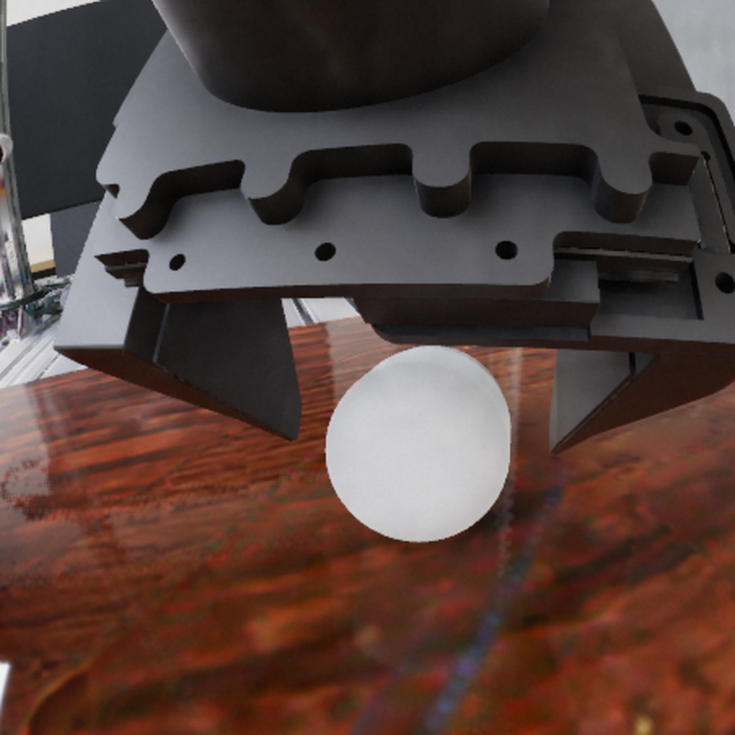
Width-wise, the white light bulb @ (431, 483) comes in at 4.2cm.
The depth of the white light bulb @ (431, 483) is 10.9cm.
